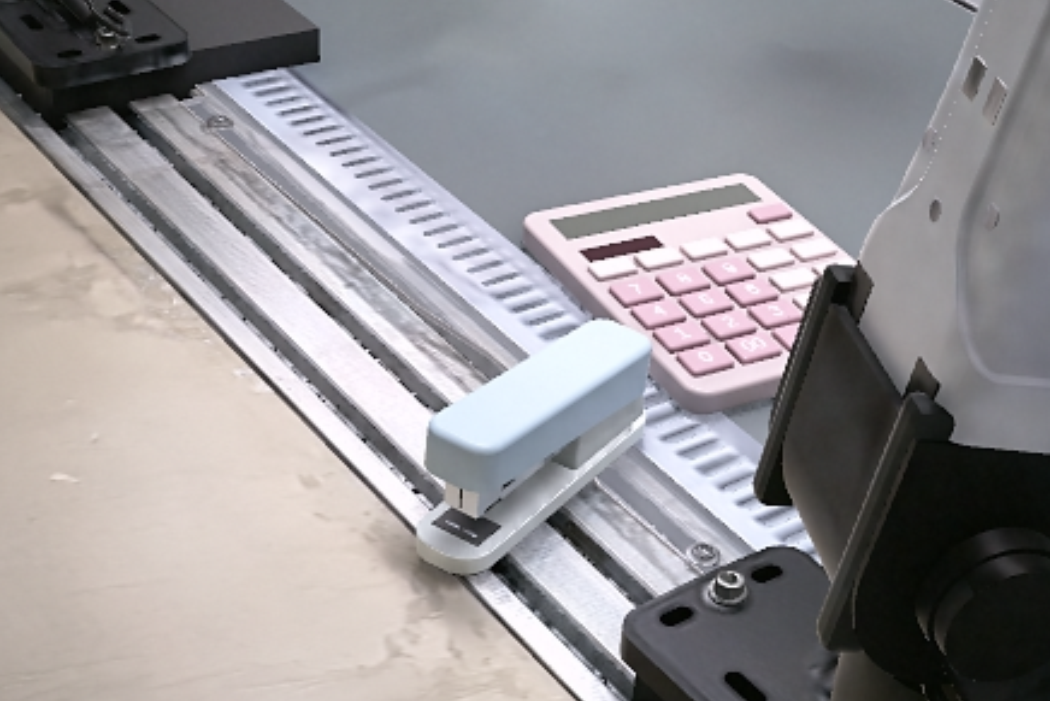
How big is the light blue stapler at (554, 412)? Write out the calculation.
True span ≈ 10.7 cm
Edge pixels: (417, 530), (645, 335)
Span in the image = sqrt((645 - 417)^2 + (530 - 335)^2) = 300 px
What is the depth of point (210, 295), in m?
0.676
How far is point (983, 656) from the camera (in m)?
0.381
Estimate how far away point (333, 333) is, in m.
0.667
